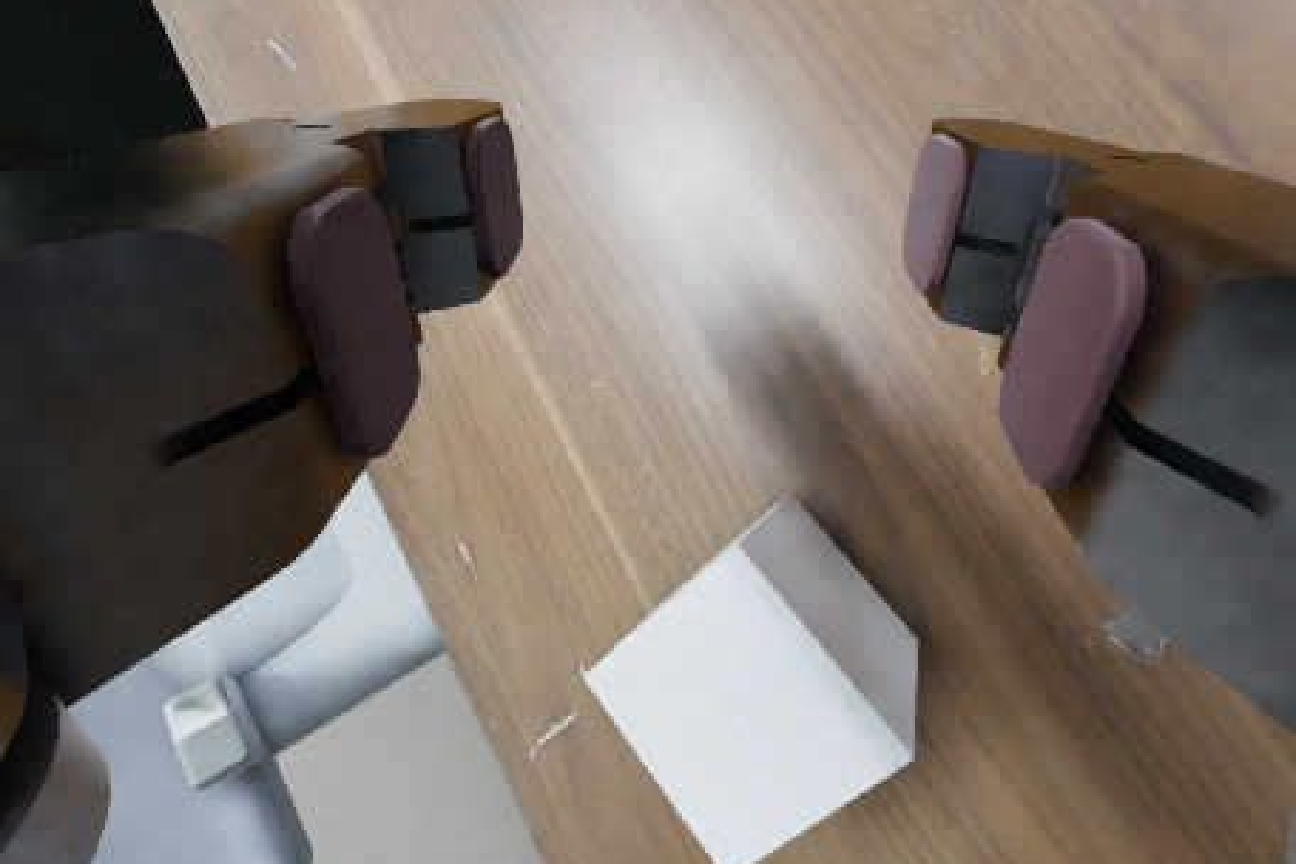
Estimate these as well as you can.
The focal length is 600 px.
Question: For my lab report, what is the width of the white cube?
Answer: 8.7 centimetres

